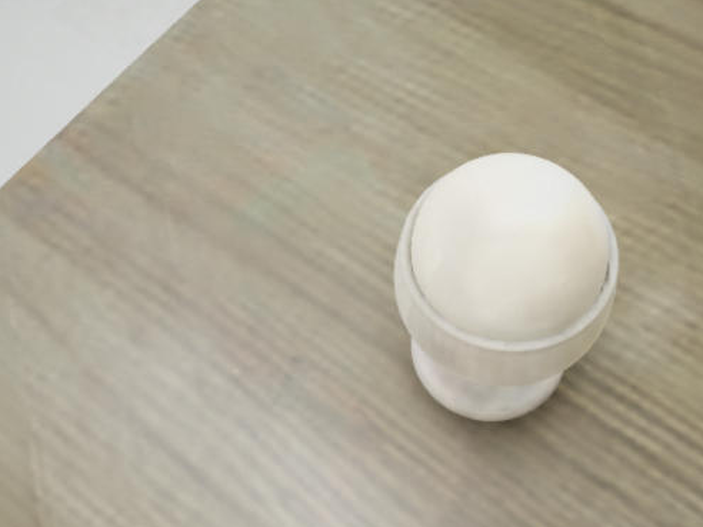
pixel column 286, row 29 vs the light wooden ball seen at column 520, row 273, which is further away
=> pixel column 286, row 29
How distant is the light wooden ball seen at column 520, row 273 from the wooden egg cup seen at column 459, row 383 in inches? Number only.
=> 2.6
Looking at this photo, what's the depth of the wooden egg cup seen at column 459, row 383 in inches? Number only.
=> 8.7
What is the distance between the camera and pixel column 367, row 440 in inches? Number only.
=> 8.8
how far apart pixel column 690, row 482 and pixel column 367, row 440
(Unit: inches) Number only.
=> 3.2
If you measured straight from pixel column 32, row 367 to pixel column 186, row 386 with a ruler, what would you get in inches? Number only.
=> 1.7
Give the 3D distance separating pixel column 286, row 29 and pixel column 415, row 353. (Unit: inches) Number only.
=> 4.9
